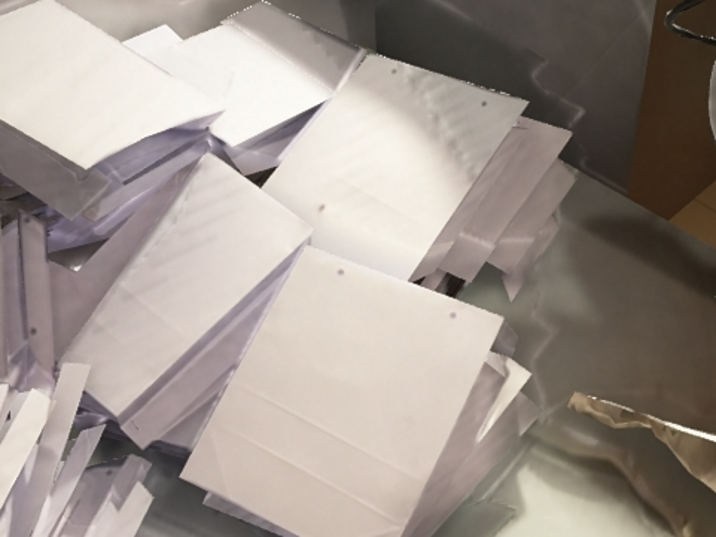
The image puts the spot at pixel (310, 500) at a depth of 0.739m.
The straight-line distance between the spot at pixel (334, 341) and the spot at pixel (210, 467) is 0.113m.
The camera is separated from the spot at pixel (235, 210) by 0.841m.
